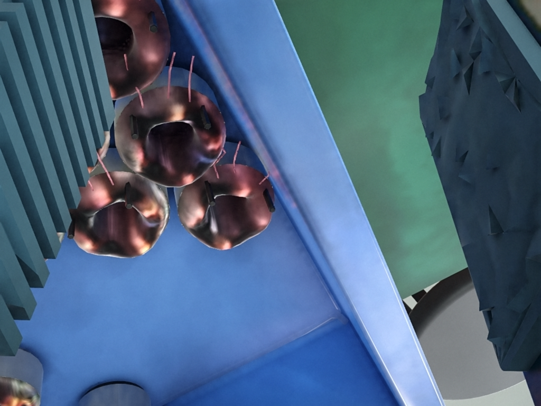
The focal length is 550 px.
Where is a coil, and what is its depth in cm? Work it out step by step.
Pixel: (232, 199)
Edge pixels: (190, 234), (264, 168)
Size in the image = √((264 − 190)² + (234 − 168)²) = 99 px
Real size ≈ 3.6 cm
Depth = focal length × real size / size in the image = 550 × 3.6 / 99 = 20.0 cm
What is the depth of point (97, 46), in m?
0.07
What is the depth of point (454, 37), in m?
0.06
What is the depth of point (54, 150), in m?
0.06
